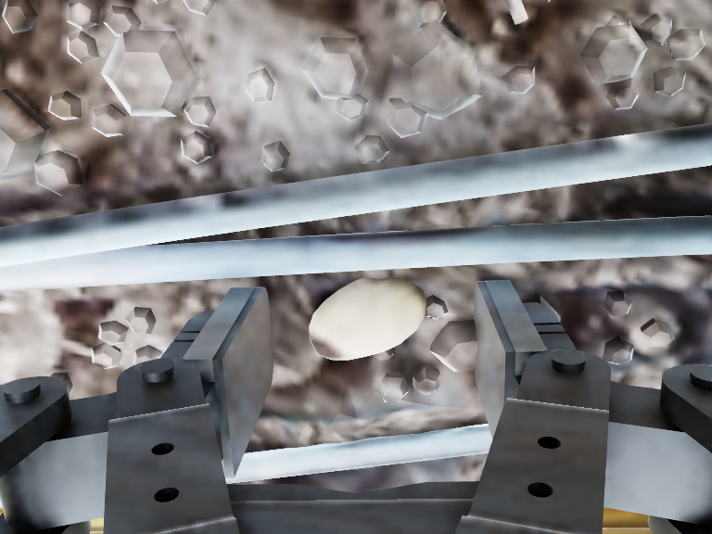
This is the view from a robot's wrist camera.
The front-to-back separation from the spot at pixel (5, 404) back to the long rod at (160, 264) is 4.0 centimetres.
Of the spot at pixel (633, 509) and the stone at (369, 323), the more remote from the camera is the stone at (369, 323).
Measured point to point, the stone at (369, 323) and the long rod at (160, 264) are 4.2 centimetres apart.
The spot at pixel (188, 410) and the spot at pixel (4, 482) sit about 3.6 centimetres from each other.
